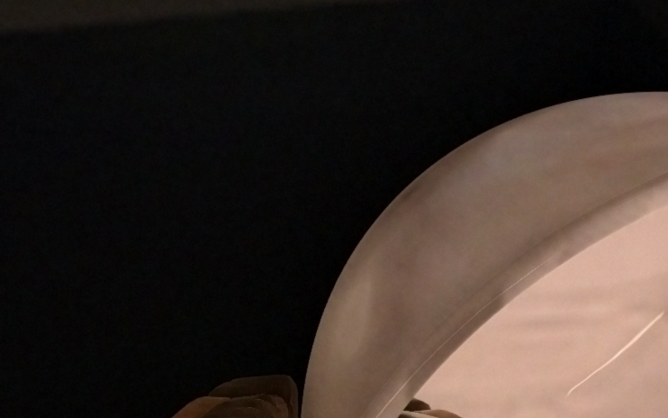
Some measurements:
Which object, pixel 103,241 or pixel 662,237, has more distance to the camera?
pixel 103,241

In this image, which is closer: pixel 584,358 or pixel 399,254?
pixel 399,254

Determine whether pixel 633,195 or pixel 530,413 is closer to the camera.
pixel 633,195

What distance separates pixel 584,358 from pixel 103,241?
roughly 296 mm

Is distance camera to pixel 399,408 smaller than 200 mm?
yes

